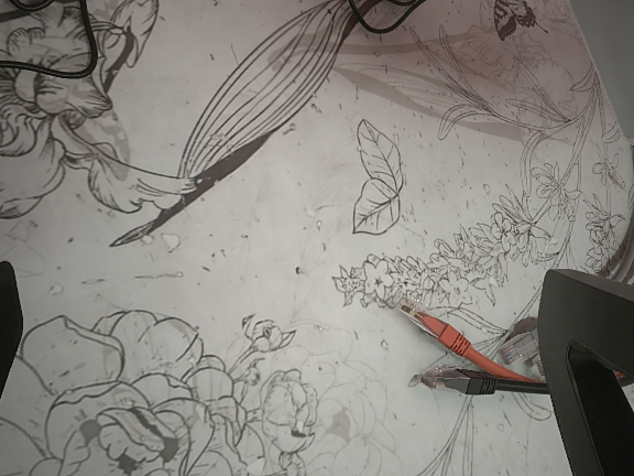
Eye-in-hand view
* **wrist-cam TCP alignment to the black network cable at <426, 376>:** Right by 0.054 metres, down by 0.134 metres.
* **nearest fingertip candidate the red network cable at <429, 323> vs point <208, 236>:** Point <208, 236>.
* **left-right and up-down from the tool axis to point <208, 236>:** Left by 0.040 metres, down by 0.059 metres.
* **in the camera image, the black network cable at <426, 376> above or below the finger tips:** Below.
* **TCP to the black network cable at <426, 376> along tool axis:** 0.150 metres.
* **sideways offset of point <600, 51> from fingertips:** Right by 0.113 metres.
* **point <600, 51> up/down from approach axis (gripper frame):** Up by 0.011 metres.
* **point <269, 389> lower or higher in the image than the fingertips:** Lower.
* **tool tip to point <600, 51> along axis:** 0.164 metres.
